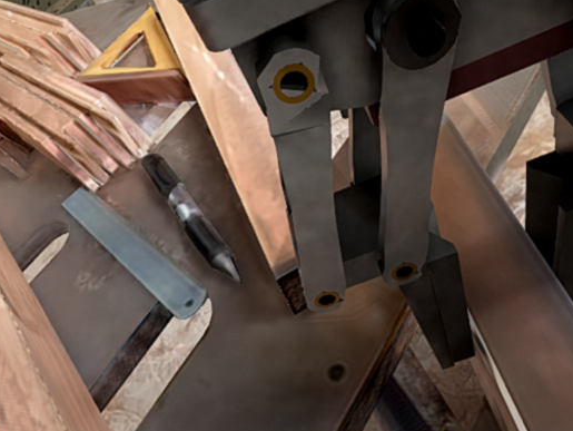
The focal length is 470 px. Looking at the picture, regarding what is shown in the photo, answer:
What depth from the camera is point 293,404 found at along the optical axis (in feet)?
0.640

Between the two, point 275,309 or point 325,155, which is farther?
point 275,309

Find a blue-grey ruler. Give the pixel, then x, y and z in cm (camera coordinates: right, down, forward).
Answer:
(121, 246), at (-10.2, 2.1, 30.2)

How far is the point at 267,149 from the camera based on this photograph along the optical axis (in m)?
0.264

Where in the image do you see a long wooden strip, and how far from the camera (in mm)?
(37, 123), 382 mm

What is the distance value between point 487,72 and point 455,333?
0.287 ft

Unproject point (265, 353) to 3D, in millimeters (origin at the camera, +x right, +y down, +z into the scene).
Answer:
(-9, 65, 216)

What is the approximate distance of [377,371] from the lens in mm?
193

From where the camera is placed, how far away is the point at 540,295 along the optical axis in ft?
0.417

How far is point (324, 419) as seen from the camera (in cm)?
18.6

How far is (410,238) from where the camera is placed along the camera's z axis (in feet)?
0.313

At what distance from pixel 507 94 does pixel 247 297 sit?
18.3cm

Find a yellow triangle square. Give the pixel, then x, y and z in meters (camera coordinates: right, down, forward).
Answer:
[127, 80], at (-0.124, -0.104, 0.395)

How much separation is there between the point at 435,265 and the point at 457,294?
1.7cm

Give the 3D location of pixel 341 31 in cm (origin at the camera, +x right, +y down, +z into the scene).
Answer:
(0.8, -2.5, 6.9)

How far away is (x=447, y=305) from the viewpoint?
5.00 inches

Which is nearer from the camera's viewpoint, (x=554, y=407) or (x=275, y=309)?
(x=554, y=407)

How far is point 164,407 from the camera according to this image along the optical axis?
218 millimetres

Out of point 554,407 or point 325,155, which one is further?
point 554,407

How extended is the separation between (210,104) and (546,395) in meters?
0.258
